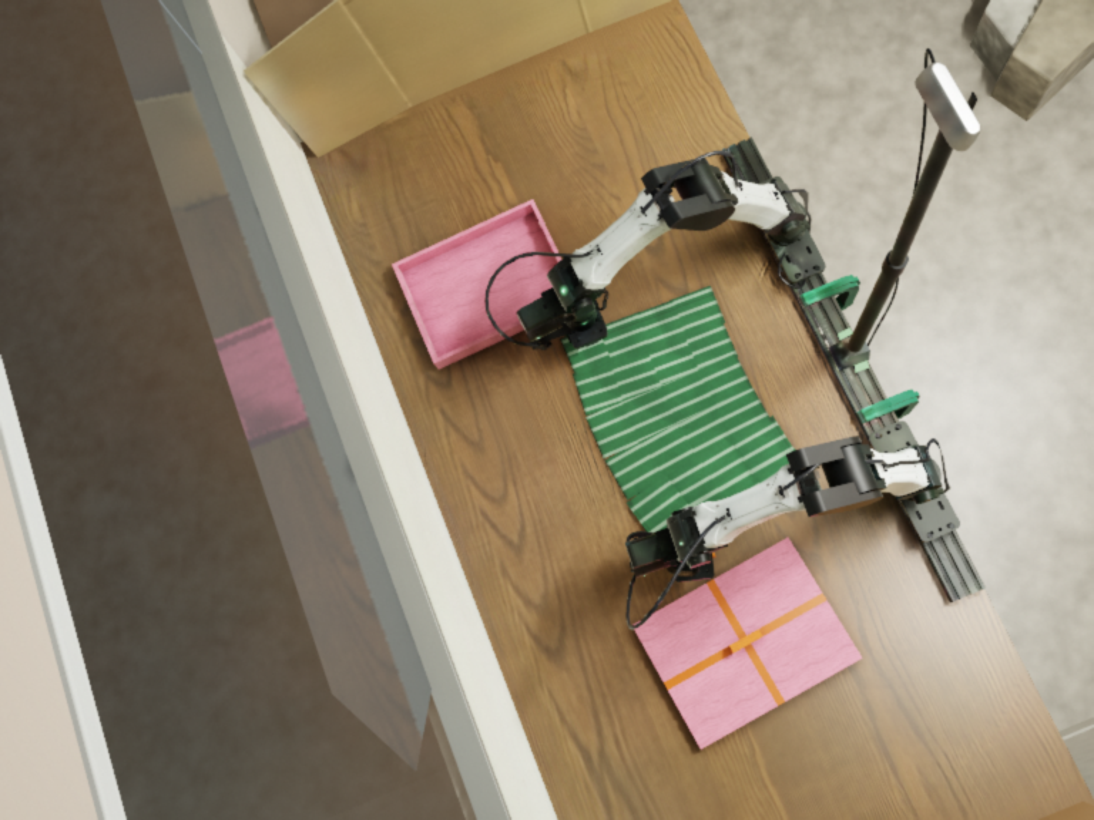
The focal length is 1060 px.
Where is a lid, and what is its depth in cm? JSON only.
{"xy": [708, 674], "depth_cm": 176.2}
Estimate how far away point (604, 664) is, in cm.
180.8
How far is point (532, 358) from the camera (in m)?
1.955
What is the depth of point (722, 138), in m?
2.007
